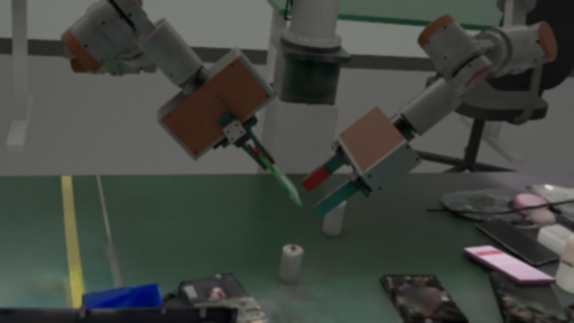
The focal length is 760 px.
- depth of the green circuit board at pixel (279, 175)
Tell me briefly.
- About 3.7 ft from the camera.
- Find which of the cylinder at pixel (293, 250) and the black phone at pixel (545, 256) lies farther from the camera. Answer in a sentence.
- The black phone is the farther one.
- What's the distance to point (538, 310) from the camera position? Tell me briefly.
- Close to 4.1 ft.
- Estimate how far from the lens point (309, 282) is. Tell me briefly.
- About 4.1 ft.
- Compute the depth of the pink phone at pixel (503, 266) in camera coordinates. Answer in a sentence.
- The camera is 4.4 ft from the pink phone at pixel (503, 266).
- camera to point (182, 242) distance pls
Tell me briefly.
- Roughly 4.3 ft from the viewpoint.
